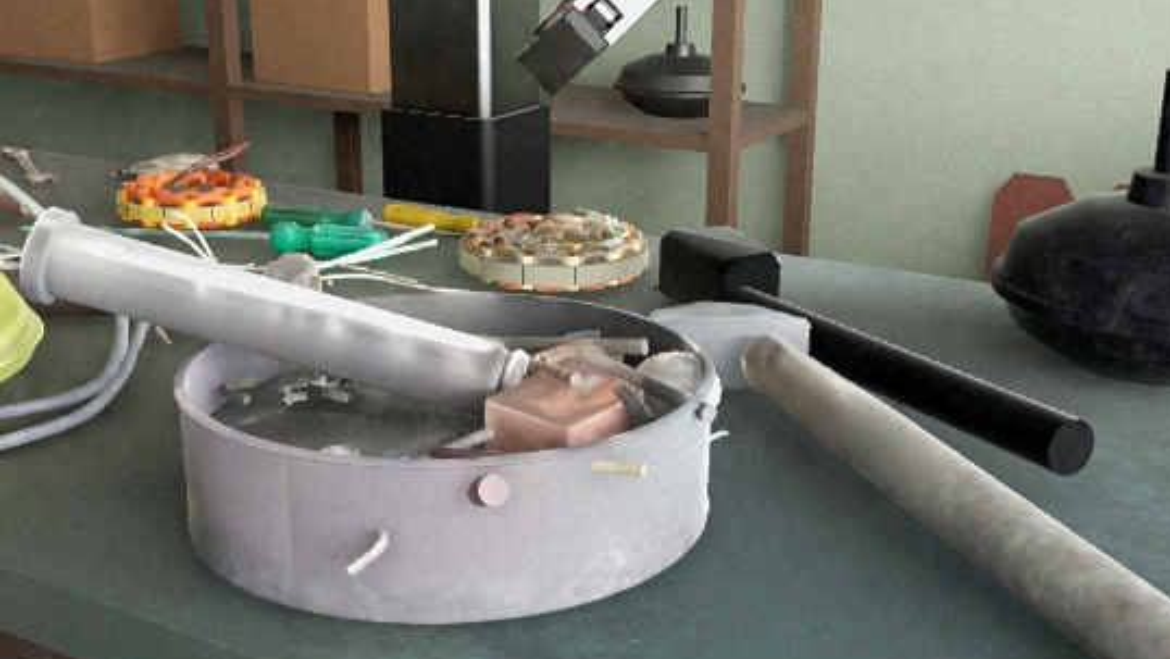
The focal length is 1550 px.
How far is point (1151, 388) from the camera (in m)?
0.897
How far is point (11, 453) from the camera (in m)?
0.753
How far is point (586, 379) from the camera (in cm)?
68.8
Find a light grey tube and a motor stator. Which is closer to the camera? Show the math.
Light grey tube: pixel (420, 362), depth ≈ 68.3 cm
Motor stator: pixel (592, 257), depth ≈ 104.3 cm
Compare the depths: 68.3 < 104.3
Answer: light grey tube
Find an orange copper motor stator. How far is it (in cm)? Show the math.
Position in the image: (229, 194)
Edge pixels: (127, 219), (254, 179)
Span in the image = √((254 - 127)² + (219 - 179)²) = 133 px
Real span ≈ 10.1 cm
Distance from the camera = focal length · real span / span in the image = 1550 · 10.1 / 133 = 117.7 cm
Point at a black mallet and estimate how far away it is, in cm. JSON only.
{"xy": [753, 279], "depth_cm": 96.1}
